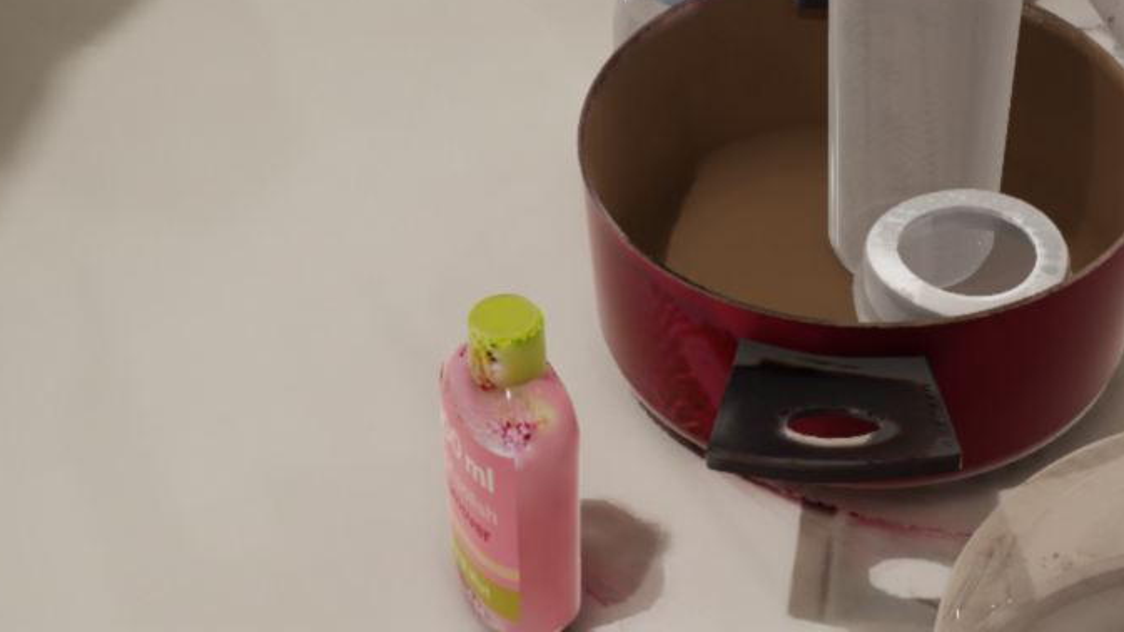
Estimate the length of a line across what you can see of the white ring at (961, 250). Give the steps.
Real size ≈ 6.1 cm
Edge pixels: (865, 267), (1060, 234)
Size in the image = √((1060 − 865)² + (267 − 234)²) = 198 px
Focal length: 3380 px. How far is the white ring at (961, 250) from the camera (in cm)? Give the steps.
Distance = focal length × real size ÷ size in the image = 3380 × 6.1 ÷ 198 = 104.1 cm
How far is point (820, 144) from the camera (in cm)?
115.4
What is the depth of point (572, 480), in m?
0.955
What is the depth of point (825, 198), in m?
1.141
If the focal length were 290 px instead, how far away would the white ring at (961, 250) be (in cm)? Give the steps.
Distance = focal length × real size ÷ size in the image = 290 × 6.1 ÷ 198 = 8.9 cm
